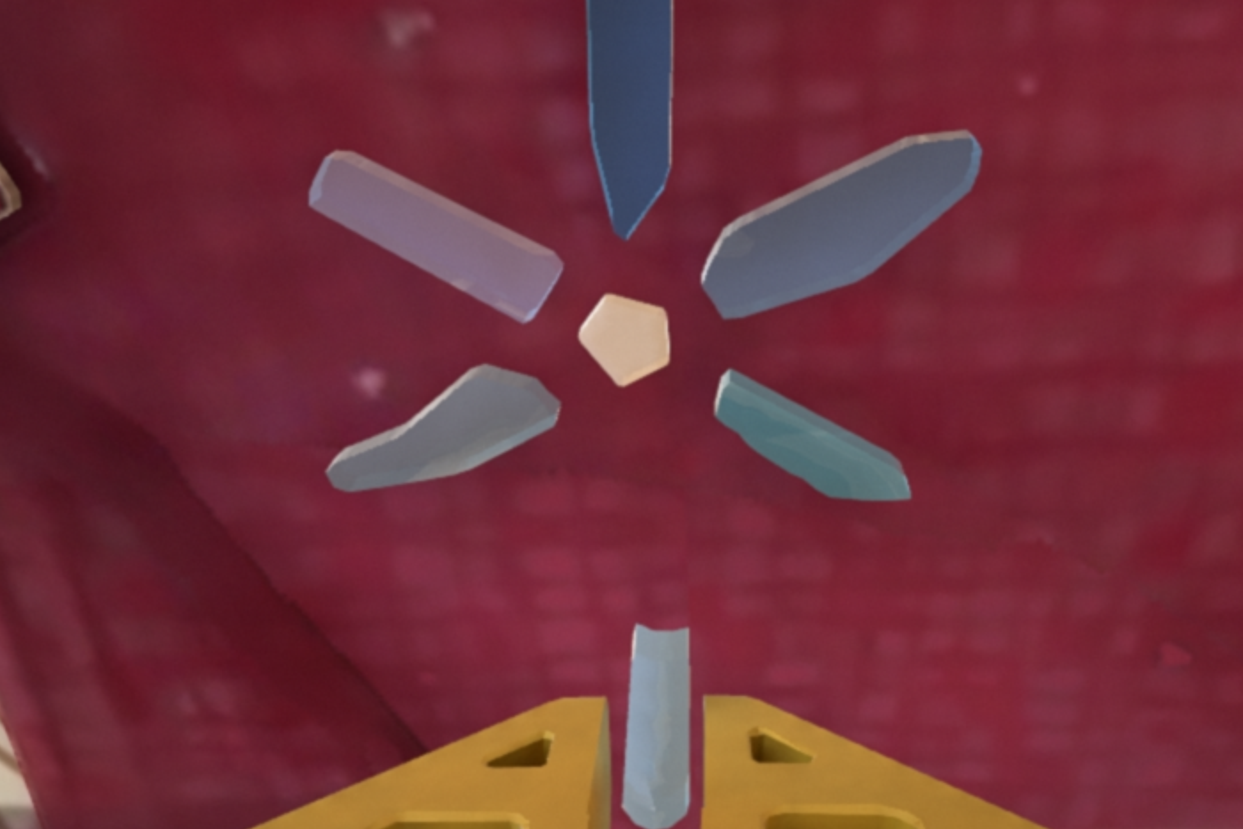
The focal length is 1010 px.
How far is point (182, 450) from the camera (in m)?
0.125
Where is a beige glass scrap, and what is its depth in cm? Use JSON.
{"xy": [618, 331], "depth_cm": 11.3}
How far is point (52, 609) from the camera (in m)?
0.136
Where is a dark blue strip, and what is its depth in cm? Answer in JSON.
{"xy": [634, 59], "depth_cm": 9.9}
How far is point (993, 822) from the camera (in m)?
0.069
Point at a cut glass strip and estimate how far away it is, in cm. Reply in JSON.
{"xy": [663, 801], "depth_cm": 9.1}
